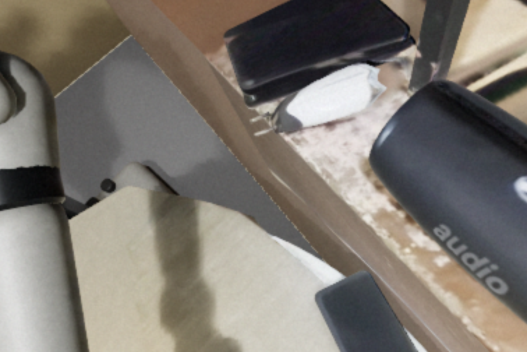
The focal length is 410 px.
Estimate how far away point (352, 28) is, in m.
0.400
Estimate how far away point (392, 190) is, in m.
0.303
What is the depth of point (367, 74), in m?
0.382
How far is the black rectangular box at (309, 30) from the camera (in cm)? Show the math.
Real size ~ 16.0 cm
Endpoints: (230, 57), (386, 5)
Size in pixels = sqrt((386 - 230)**2 + (57 - 5)**2) = 164 px
Distance from the camera = focal length * real size / size in pixels = 410 * 16.0 / 164 = 40.0 cm
